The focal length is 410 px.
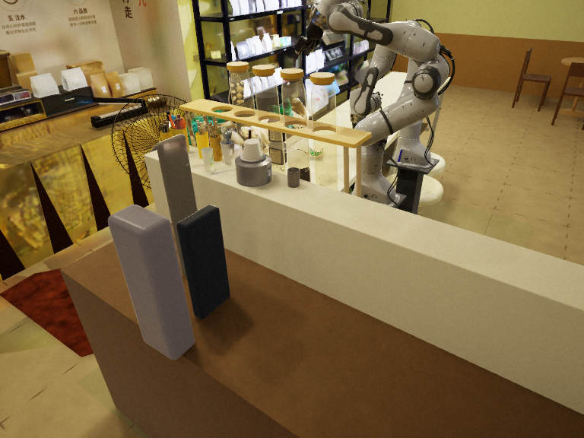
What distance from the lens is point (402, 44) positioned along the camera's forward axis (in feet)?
4.84

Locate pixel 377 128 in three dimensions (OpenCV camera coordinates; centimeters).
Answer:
(35.0, -36.9, 166.5)

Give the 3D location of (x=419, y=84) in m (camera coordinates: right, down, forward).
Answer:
(0.459, -0.483, 1.466)

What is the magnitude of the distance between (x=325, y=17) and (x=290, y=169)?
0.61m

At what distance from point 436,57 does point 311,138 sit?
1.756 ft

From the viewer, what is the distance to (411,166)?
2205 millimetres

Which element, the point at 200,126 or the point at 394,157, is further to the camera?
the point at 394,157

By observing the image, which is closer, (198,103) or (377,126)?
(377,126)

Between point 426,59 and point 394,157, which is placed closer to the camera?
point 426,59

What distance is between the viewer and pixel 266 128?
1.66 m

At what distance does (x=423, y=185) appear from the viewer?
9.060ft

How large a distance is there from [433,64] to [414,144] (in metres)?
0.74

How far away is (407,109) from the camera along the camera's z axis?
1.59m

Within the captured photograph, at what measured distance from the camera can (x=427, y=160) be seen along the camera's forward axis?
2.16 metres

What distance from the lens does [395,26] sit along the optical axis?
4.801 ft

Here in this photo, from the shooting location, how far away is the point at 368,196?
6.130 feet

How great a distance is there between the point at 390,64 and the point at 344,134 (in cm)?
75.6
